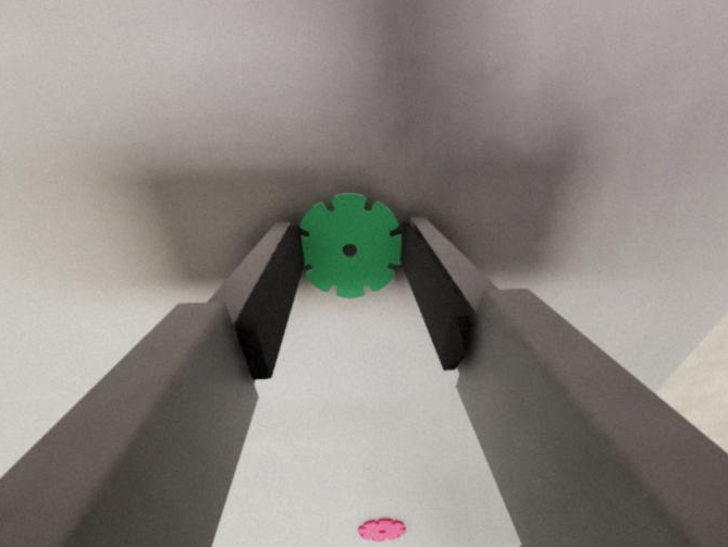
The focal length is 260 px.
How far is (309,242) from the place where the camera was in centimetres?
7.9

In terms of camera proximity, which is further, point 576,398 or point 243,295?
point 243,295

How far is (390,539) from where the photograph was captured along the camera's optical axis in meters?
0.178

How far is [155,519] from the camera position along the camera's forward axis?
0.020 m

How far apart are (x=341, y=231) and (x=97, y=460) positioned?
2.63 inches

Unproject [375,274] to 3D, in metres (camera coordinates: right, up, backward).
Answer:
(0.004, -0.001, -0.085)

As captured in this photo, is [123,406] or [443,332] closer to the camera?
[123,406]

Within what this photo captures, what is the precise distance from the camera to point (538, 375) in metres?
0.026

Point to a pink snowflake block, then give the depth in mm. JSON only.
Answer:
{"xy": [377, 533], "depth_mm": 173}

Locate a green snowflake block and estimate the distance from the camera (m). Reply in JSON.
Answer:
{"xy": [332, 242], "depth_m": 0.079}

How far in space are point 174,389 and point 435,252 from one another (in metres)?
0.050

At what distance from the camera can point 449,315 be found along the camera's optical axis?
4.2 cm

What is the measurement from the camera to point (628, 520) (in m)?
0.018

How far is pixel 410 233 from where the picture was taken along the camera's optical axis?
0.070 m

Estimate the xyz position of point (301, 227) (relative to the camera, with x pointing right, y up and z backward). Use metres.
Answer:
(-0.018, 0.013, -0.077)

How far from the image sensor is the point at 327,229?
0.077 meters

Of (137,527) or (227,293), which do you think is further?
(227,293)

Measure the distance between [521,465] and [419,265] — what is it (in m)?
0.039
